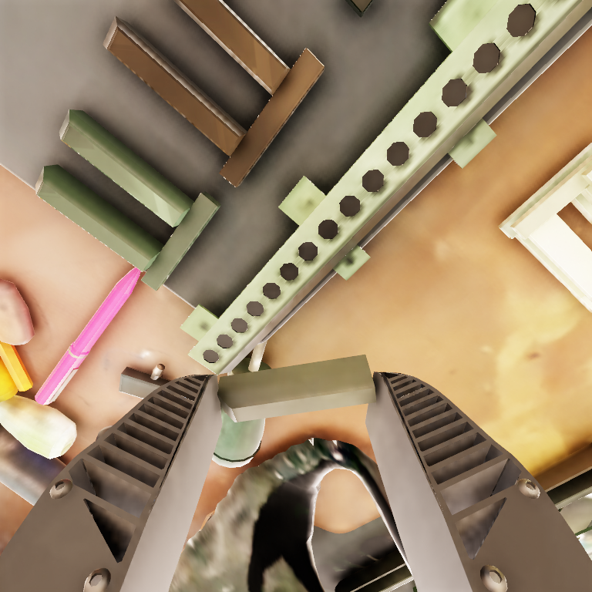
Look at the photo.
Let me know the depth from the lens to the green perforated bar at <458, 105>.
10.2 cm
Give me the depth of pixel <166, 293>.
17.6 cm
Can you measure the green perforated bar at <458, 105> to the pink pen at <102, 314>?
18.3 cm
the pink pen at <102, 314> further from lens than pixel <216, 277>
yep
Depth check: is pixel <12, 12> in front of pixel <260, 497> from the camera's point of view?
yep
